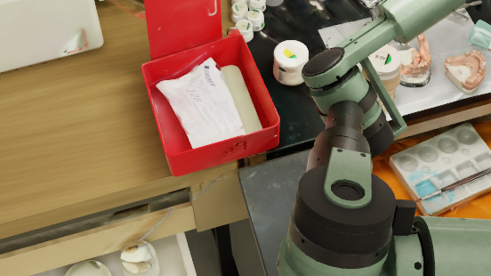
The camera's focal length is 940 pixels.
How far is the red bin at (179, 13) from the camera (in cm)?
160.9
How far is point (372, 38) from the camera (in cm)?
116.4
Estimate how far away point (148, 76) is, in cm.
155.9
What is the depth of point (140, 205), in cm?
150.7
